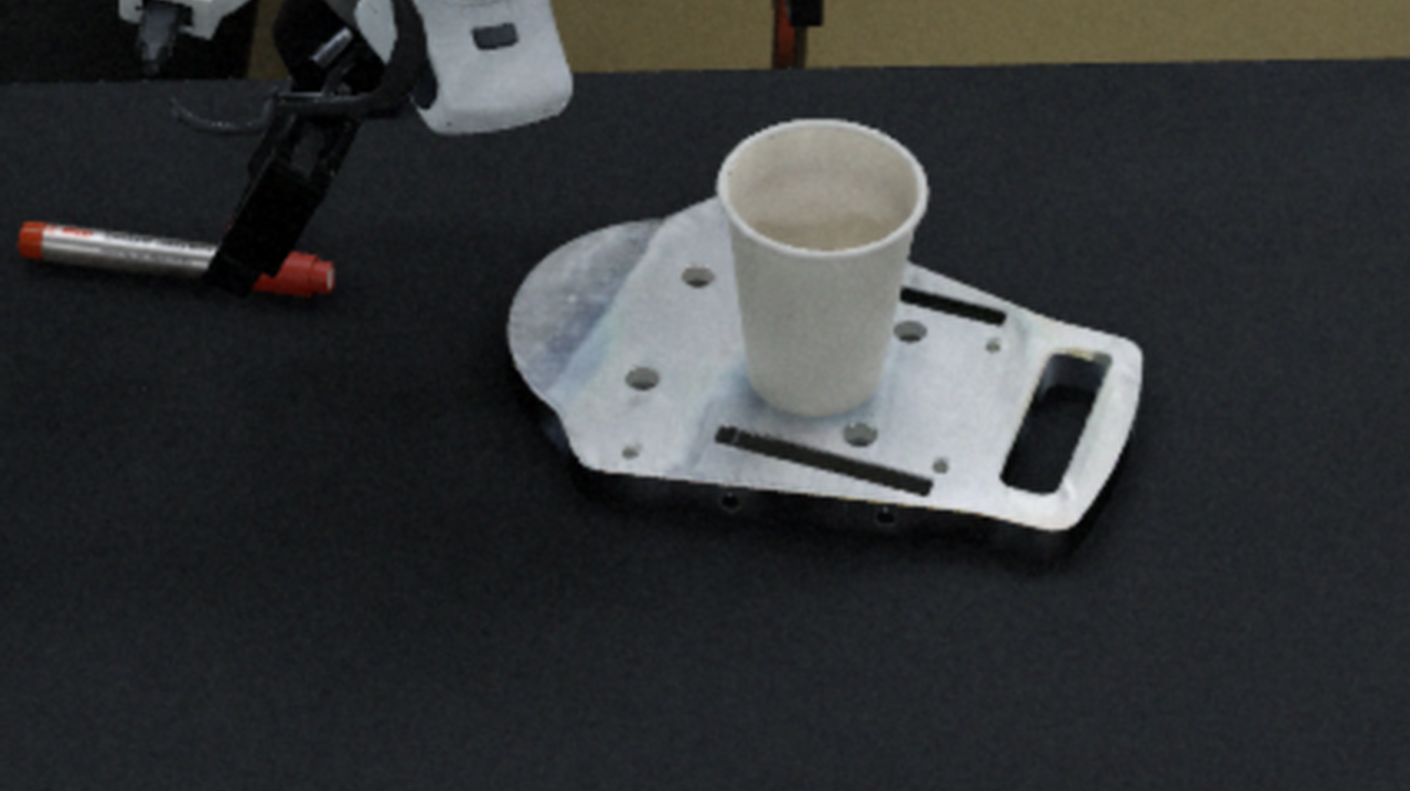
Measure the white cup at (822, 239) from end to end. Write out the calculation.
Physical size ≈ 13.0 cm
Edges: (822, 119), (822, 416)
Size in pixels = 416 - 119 = 297 px
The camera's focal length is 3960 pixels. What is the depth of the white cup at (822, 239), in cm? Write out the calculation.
Depth = focal length × physical size / size in pixels = 3960 × 13.0 / 297 = 173.3 cm
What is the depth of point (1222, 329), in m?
1.83
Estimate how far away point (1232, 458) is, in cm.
177.1
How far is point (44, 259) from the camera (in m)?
1.77
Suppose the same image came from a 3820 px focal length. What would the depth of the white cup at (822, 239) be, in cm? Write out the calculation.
Depth = focal length × physical size / size in pixels = 3820 × 13.0 / 297 = 167.2 cm
